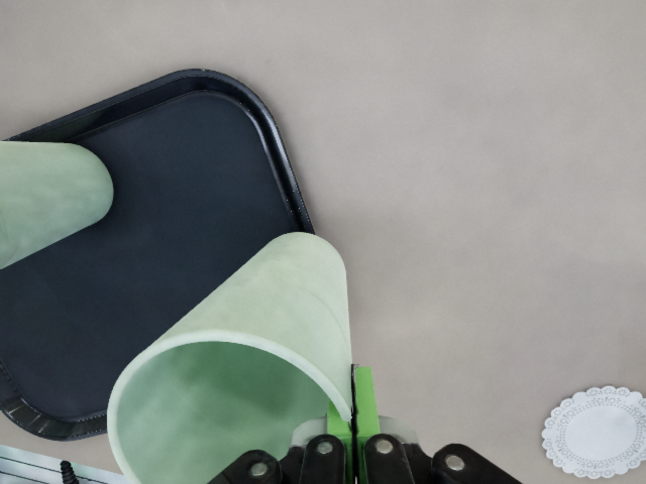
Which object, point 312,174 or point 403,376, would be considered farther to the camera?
point 403,376

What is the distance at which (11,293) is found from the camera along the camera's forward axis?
352 mm

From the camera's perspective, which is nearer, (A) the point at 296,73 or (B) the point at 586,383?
(A) the point at 296,73

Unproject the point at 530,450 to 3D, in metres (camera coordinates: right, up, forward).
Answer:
(0.189, -0.190, 0.357)

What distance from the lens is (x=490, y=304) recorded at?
32.1 centimetres

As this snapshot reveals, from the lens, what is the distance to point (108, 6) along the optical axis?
281mm

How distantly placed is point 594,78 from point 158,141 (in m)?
0.316

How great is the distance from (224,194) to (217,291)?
0.509 feet

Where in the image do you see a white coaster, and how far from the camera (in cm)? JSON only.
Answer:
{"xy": [608, 448], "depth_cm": 34.8}

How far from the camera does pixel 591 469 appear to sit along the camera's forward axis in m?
0.355

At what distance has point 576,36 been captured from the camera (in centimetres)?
26.2

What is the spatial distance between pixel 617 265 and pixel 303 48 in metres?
0.289

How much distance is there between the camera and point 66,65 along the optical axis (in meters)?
0.295

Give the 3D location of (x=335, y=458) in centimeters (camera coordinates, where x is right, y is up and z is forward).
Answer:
(0.4, -6.0, 10.9)

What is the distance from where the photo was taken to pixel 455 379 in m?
0.343

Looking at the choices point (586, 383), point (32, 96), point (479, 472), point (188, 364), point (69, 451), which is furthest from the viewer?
point (69, 451)

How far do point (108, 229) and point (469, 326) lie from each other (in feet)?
1.024

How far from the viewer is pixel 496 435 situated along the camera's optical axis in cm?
35.6
